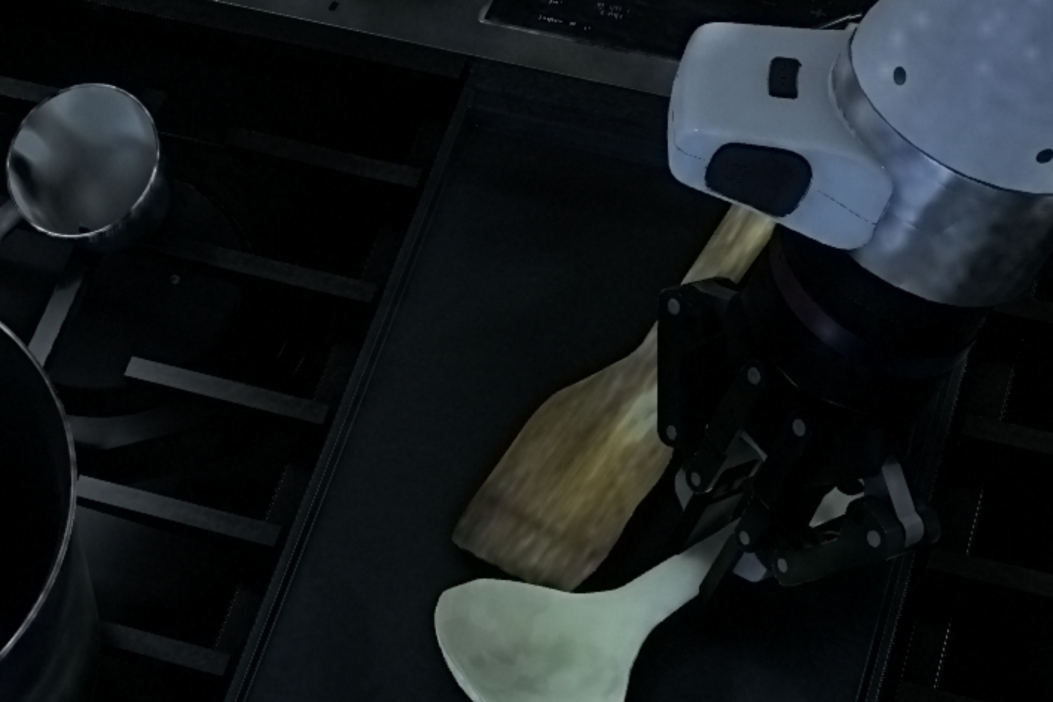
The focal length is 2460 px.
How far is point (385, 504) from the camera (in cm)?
95.7
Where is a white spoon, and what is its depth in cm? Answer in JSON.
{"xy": [543, 695], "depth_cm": 91.0}
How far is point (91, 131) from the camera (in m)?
1.016
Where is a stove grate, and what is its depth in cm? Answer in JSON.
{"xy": [1046, 319], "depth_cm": 96.8}
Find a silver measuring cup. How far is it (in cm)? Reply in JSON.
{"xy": [91, 164], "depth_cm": 102.5}
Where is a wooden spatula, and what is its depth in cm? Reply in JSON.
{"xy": [567, 507], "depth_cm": 94.0}
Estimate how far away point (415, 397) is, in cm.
97.9
